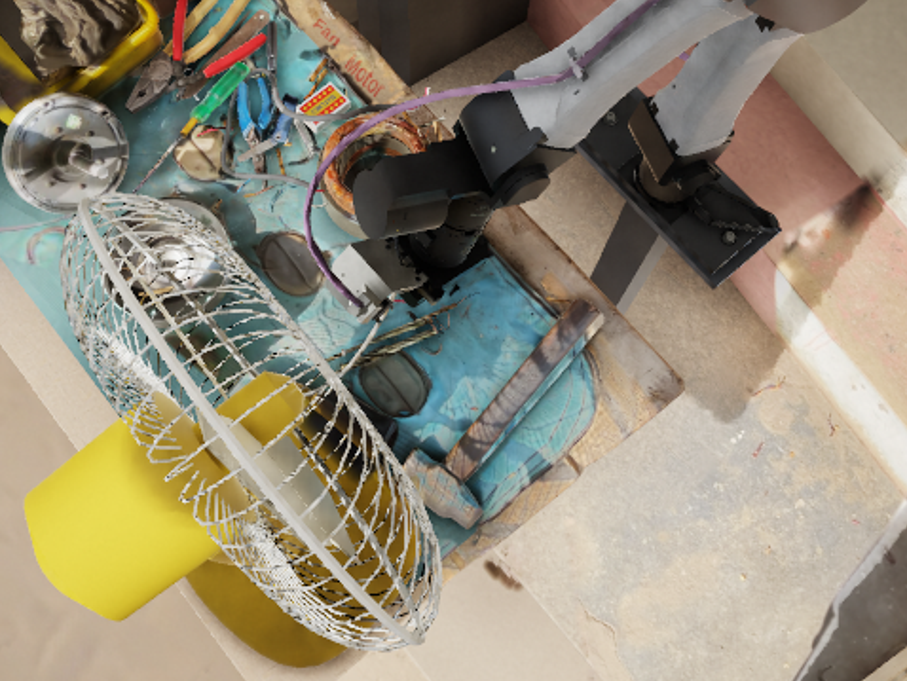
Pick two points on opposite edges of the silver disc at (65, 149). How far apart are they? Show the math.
Physical size ≈ 12.5 cm
Edges: (9, 182), (119, 120)
Apparent size = √((119 - 9)² + (182 - 120)²) = 126 px
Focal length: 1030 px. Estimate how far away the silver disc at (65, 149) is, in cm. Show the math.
Depth = focal length × physical size / apparent size = 1030 × 12.5 / 126 = 102.2 cm
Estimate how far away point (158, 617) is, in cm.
212.8
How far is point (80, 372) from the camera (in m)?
1.02
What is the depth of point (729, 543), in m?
1.80
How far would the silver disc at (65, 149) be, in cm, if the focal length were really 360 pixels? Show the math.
Depth = focal length × physical size / apparent size = 360 × 12.5 / 126 = 35.7 cm
